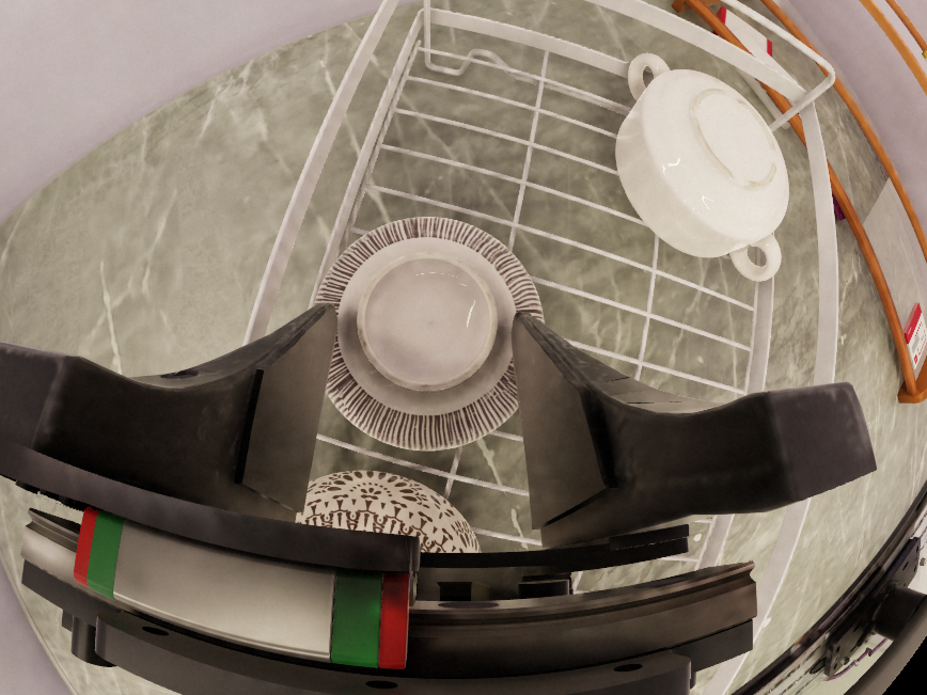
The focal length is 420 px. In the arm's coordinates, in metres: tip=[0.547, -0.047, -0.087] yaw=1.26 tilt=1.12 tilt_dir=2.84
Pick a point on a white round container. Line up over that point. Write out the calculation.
White round container: at (688, 141)
Going straight down, the gripper lands at: (423, 309)
Error right in the image ≈ 0.129 m
Error up in the image ≈ 0.090 m
Image right, in the arm's axes = (cos(yaw), sin(yaw)) = (cos(1.26), sin(1.26)) = (0.306, 0.952)
Image up, in the arm's axes = (-sin(yaw), cos(yaw)) = (-0.952, 0.306)
Move = error right × image right + error up × image up = 0.129 × (0.306, 0.952) + 0.090 × (-0.952, 0.306) = (-0.046, 0.150) m
Goal = tip + move = (0.547, -0.047) + (-0.046, 0.150) = (0.501, 0.103) m
Length of the move = √((-0.046)² + 0.150²) = 0.157 m
Lined up to begin with (within 0.02 m)? 0.157 ≥ 0.02, so no
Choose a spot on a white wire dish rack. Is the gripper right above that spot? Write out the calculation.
White wire dish rack: at (481, 26)
Going straight down, the gripper lands at: (423, 309)
Error right in the image ≈ 0.030 m
Error up in the image ≈ 0.195 m
Image right, in the arm's axes = (cos(yaw), sin(yaw)) = (cos(1.26), sin(1.26)) = (0.306, 0.952)
Image up, in the arm's axes = (-sin(yaw), cos(yaw)) = (-0.952, 0.306)
Move = error right × image right + error up × image up = 0.030 × (0.306, 0.952) + 0.195 × (-0.952, 0.306) = (-0.176, 0.088) m
Goal = tip + move = (0.547, -0.047) + (-0.176, 0.088) = (0.371, 0.041) m
Length of the move = √((-0.176)² + 0.088²) = 0.197 m
Lined up (within 0.02 m)? 0.197 ≥ 0.02, so no
